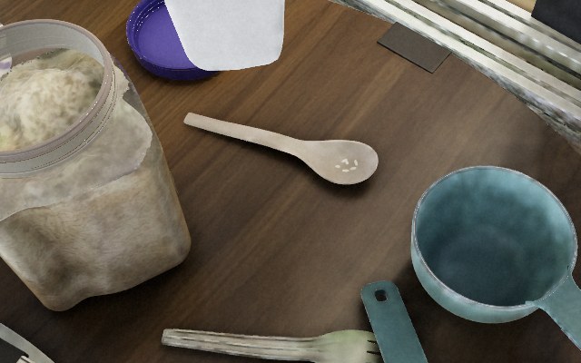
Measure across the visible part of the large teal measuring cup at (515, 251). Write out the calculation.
Actual span ≈ 9.2 cm
Opposite edges: (412, 223), (573, 267)
Span in pixels = √((573 − 412)² + (267 − 223)²) = 167 px
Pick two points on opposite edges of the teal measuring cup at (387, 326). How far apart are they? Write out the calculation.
Actual span ≈ 2.3 cm
Opposite edges: (374, 332), (409, 318)
Span in pixels = √((409 − 374)² + (332 − 318)²) = 38 px
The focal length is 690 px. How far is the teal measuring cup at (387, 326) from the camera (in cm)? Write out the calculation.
Distance = focal length × actual span / span in pixels = 690 × 2.3 / 38 = 41.8 cm
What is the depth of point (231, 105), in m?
0.517
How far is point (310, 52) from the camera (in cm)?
54.4
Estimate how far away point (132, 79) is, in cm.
53.5
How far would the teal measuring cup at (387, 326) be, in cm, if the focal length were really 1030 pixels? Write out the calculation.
Distance = focal length × actual span / span in pixels = 1030 × 2.3 / 38 = 62.3 cm
